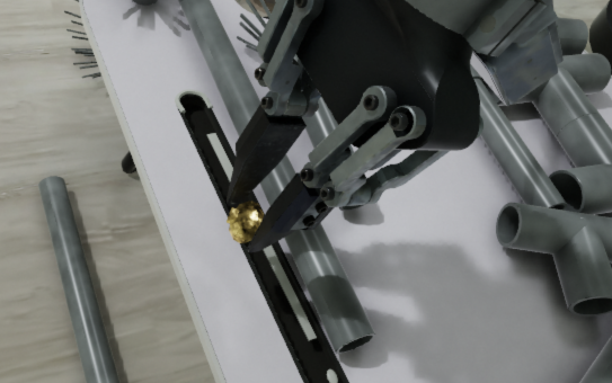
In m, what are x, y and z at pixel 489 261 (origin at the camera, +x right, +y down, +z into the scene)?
(0.110, 0.042, 0.327)

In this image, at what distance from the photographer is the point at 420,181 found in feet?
1.15

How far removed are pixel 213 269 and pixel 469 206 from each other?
0.562 ft

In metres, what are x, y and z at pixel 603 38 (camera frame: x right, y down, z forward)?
(0.430, -0.222, 0.798)

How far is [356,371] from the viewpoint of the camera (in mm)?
268

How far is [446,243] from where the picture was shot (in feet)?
1.07

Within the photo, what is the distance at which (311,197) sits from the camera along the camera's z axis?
20.8cm

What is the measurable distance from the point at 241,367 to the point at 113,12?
0.899 feet

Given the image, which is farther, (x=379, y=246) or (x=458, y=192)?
(x=458, y=192)

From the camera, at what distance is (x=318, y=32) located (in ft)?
0.64

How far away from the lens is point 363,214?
326mm

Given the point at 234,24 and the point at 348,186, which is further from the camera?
the point at 234,24

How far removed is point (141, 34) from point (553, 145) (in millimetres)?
312

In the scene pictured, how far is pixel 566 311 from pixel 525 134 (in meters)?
0.14

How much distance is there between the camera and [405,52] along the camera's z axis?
0.17 metres

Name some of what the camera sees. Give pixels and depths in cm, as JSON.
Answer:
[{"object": "long gray pipe", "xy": [60, 231], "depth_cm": 50.1}]

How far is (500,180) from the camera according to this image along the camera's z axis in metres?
0.37

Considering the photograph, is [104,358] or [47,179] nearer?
[104,358]
